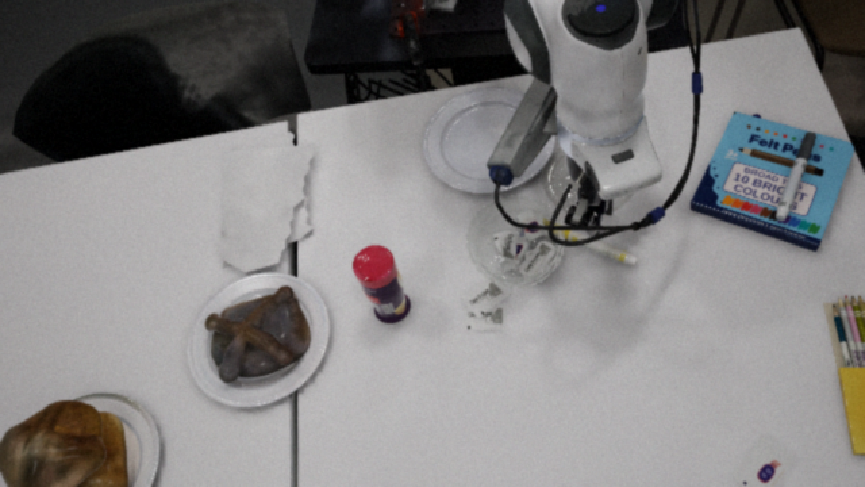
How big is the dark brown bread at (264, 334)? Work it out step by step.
Actual size ≈ 12.7 cm
Opposite edges: (211, 355), (305, 319)
Apparent size = √((305 − 211)² + (355 − 319)²) = 101 px
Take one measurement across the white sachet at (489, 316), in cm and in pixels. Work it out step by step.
Actual size ≈ 5.4 cm
Opposite edges: (463, 318), (506, 316)
Apparent size = √((506 − 463)² + (318 − 316)²) = 43 px
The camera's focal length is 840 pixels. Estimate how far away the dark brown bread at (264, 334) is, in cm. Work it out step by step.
Distance from the camera = focal length × actual size / apparent size = 840 × 12.7 / 101 = 105.6 cm
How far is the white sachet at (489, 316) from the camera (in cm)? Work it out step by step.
Distance from the camera = focal length × actual size / apparent size = 840 × 5.4 / 43 = 105.5 cm
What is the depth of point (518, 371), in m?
1.011
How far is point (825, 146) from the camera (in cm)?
108.5
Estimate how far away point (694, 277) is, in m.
1.039
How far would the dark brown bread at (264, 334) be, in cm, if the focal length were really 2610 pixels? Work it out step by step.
Distance from the camera = focal length × actual size / apparent size = 2610 × 12.7 / 101 = 328.2 cm
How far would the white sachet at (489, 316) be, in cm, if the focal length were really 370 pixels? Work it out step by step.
Distance from the camera = focal length × actual size / apparent size = 370 × 5.4 / 43 = 46.5 cm
